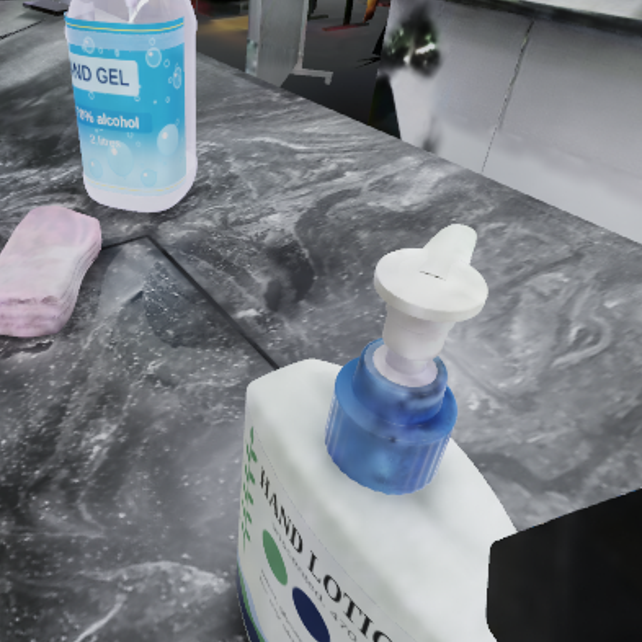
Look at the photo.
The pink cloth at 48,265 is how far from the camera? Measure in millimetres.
392 millimetres
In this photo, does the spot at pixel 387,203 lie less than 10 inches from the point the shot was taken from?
no
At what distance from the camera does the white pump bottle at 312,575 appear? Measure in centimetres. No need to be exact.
17 centimetres
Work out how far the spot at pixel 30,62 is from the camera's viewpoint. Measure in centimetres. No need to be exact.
87 centimetres
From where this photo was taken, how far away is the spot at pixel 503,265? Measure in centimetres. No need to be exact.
53 centimetres
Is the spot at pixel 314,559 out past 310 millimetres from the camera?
no
